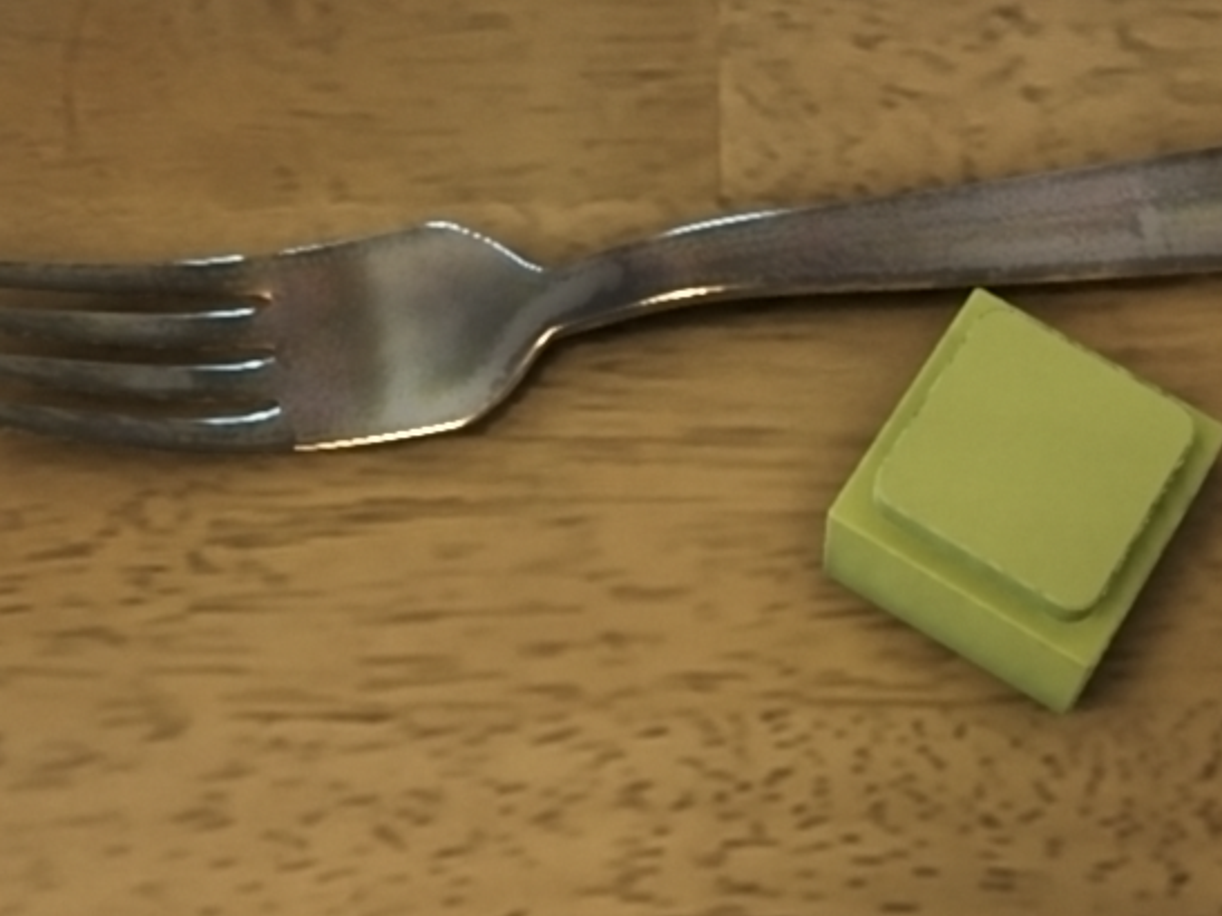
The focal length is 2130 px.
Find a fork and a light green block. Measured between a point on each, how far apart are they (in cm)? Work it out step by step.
Fork: at (358, 318), depth ~ 25.1 cm
Light green block: at (1001, 418), depth ~ 22.5 cm
Difference in the image plane ~ 7.5 cm
Depth difference = 25.1 - 22.5 = 2.6 cm
Total distance = sqrt(difference in the image plane**2 + depth difference**2) = sqrt(7.5**2 + 2.6**2) = 7.9 cm
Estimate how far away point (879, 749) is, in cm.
23.4
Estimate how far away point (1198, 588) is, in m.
0.243
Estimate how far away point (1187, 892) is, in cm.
22.9
